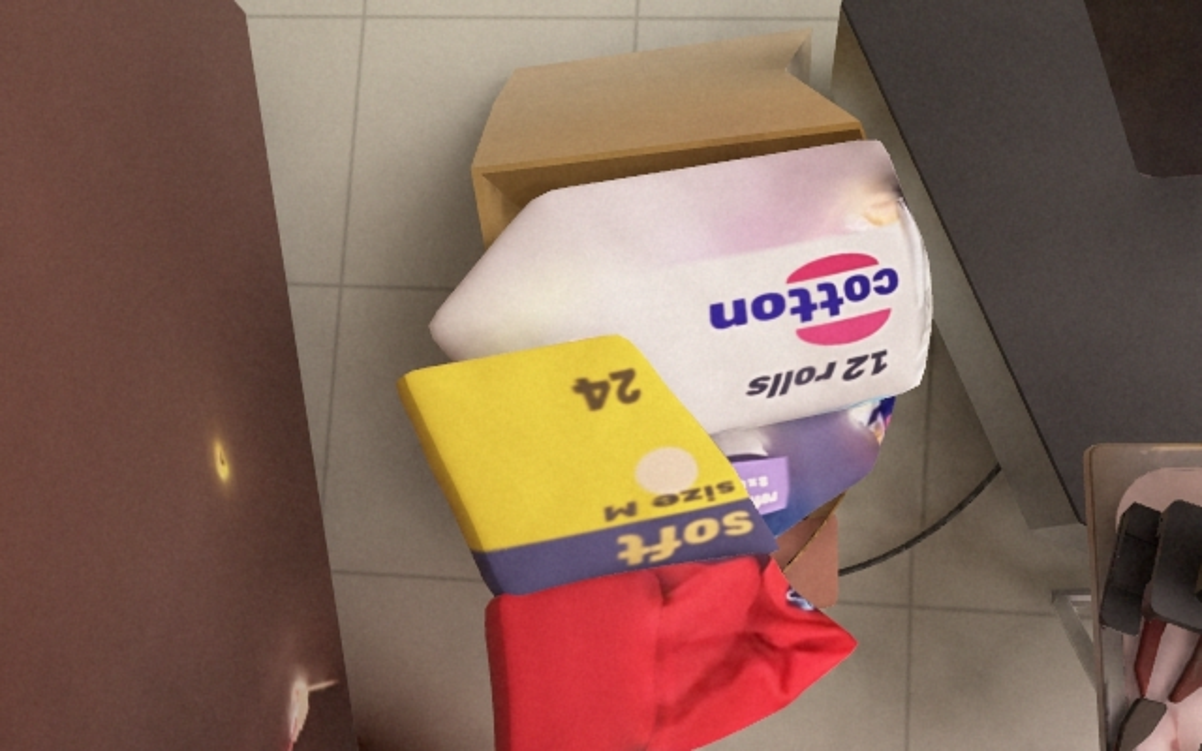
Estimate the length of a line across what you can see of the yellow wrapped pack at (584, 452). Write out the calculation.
Physical span ≈ 15.0 cm
Opposite edges: (564, 342), (607, 574)
Apparent span = sqrt((607 - 564)^2 + (574 - 342)^2) = 236 px
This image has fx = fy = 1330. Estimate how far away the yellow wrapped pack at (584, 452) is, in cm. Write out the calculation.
Depth = focal length * physical span / apparent span = 1330 * 15.0 / 236 = 84.5 cm
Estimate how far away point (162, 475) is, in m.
1.037
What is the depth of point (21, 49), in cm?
95.1
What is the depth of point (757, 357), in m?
0.910
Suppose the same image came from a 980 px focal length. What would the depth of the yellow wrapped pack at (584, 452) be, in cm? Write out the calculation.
Depth = focal length * physical span / apparent span = 980 * 15.0 / 236 = 62.3 cm
